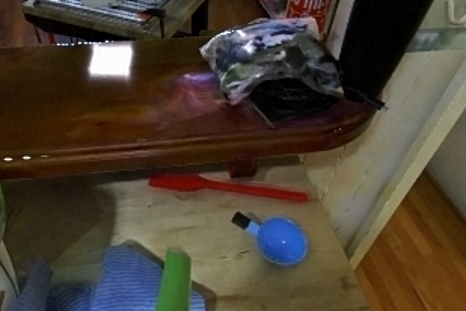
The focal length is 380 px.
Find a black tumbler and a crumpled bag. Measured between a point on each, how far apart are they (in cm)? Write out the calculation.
Black tumbler: at (377, 3), depth ≈ 44.1 cm
Crumpled bag: at (264, 62), depth ≈ 47.1 cm
Difference in the image plane ≈ 13.7 cm
Depth difference = 47.1 - 44.1 = 3.0 cm
Distance = √(difference in the image plane² + depth difference²) = √(13.7² + 3.0²) = 14.0 cm
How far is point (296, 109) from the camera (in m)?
0.509
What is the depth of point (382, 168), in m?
0.871
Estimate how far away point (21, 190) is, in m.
0.634
